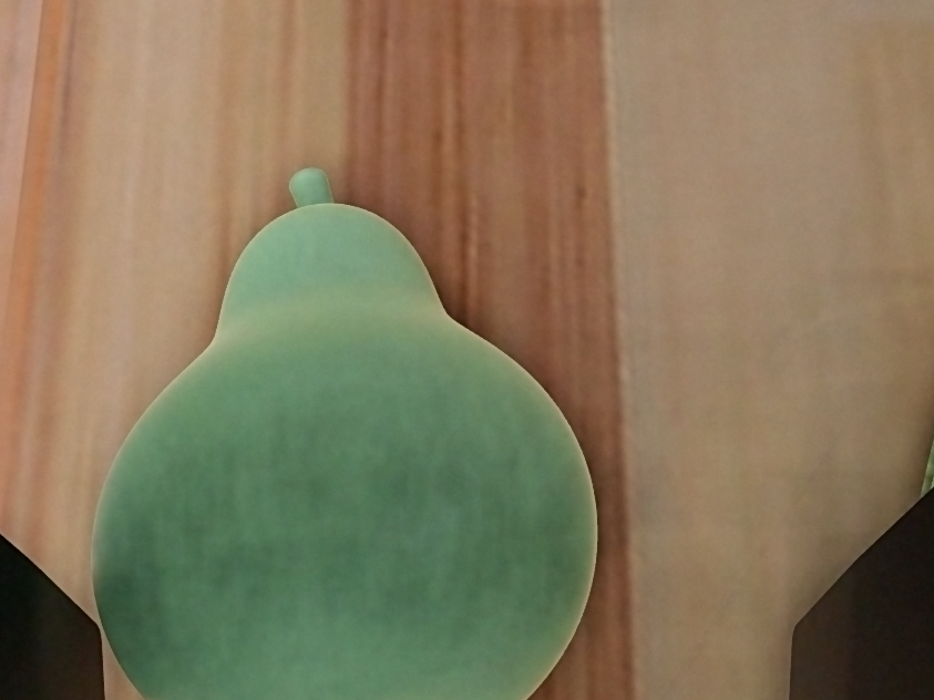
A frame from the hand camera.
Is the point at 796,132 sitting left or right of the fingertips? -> Right
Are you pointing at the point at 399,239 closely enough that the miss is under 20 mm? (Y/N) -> N
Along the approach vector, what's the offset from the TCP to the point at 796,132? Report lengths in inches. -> 1.4 in
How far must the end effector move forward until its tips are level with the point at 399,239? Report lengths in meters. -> 0.013 m
